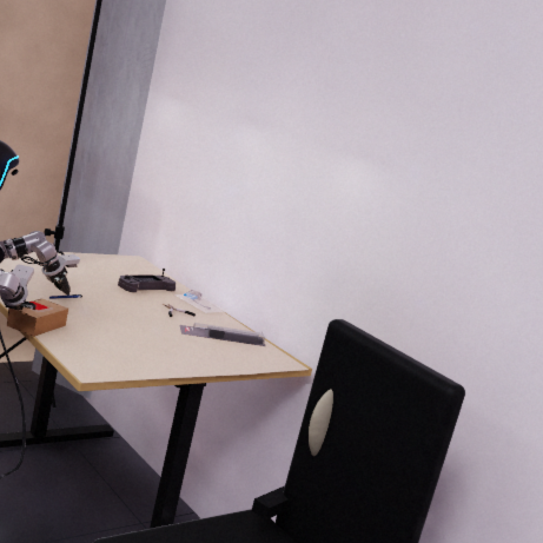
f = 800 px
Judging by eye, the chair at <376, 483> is 6 feet from the camera.
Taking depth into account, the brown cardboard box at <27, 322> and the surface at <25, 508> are 3 feet apart.
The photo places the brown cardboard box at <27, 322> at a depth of 7 feet.
